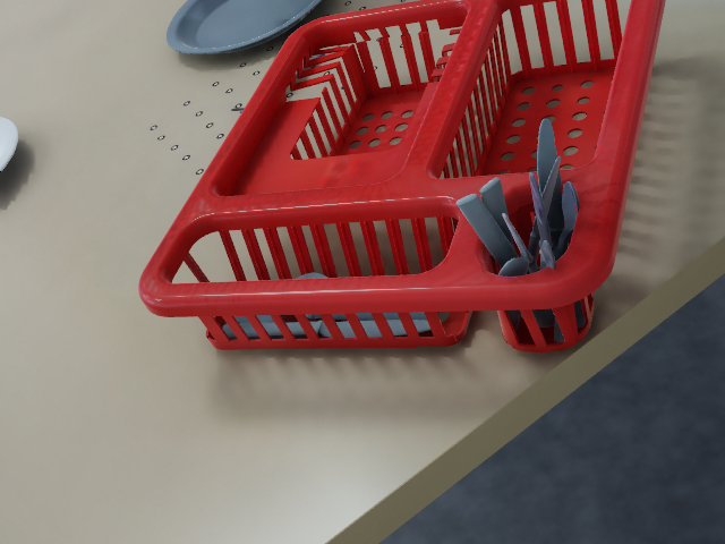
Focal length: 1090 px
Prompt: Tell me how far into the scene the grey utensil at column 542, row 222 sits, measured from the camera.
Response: 53.4cm

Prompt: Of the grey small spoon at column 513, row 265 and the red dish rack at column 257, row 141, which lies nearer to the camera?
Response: The grey small spoon

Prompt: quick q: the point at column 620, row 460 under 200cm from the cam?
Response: Yes

